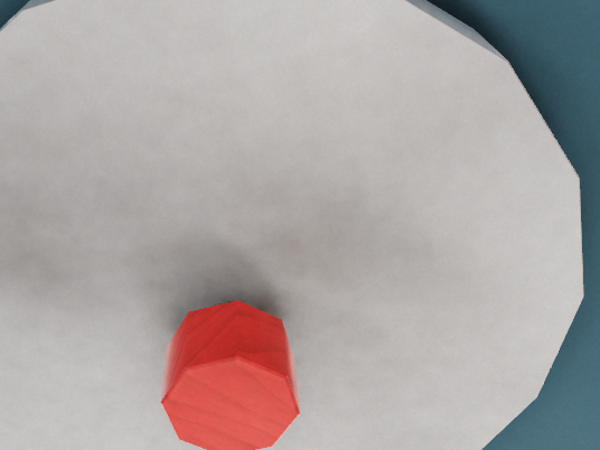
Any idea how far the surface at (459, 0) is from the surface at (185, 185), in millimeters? 69 millimeters.
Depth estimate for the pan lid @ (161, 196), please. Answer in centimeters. 14.4 centimeters.
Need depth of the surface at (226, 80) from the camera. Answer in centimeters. 13.2 centimeters.
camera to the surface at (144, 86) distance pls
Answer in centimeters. 13.1 centimeters.
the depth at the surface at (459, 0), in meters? 0.152 meters.
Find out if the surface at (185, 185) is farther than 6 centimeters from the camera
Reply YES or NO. YES.
